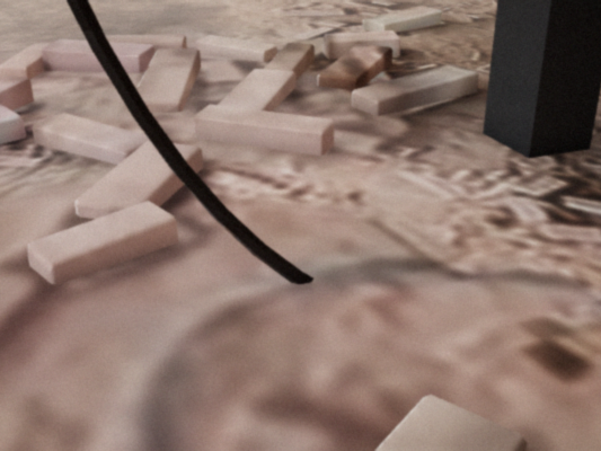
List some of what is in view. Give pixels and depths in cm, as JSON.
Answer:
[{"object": "black power cord", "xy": [132, 100], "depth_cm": 23.8}, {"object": "pale pink rectangular block", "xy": [272, 135], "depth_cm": 43.0}]

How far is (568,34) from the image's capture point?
1.326ft

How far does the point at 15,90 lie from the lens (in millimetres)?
505

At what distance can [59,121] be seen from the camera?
442 millimetres

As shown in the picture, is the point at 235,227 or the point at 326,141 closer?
the point at 235,227

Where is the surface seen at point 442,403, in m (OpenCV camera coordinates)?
(0.038, 0.048, 0.215)

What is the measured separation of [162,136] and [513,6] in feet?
0.80

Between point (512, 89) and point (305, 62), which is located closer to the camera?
point (512, 89)

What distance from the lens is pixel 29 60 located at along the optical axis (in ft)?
1.95

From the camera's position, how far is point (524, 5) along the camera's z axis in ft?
1.34

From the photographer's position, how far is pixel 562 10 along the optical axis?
0.40m

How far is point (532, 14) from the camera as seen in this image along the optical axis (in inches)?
15.94

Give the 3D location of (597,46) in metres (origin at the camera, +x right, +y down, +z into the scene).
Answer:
(0.155, -0.093, 0.415)

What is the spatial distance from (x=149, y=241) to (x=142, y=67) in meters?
0.30

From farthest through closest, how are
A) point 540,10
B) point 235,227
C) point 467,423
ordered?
point 540,10 → point 235,227 → point 467,423

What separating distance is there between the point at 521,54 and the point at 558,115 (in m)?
0.04

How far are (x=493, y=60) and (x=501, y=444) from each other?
28.8 centimetres

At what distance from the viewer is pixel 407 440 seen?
0.20 metres
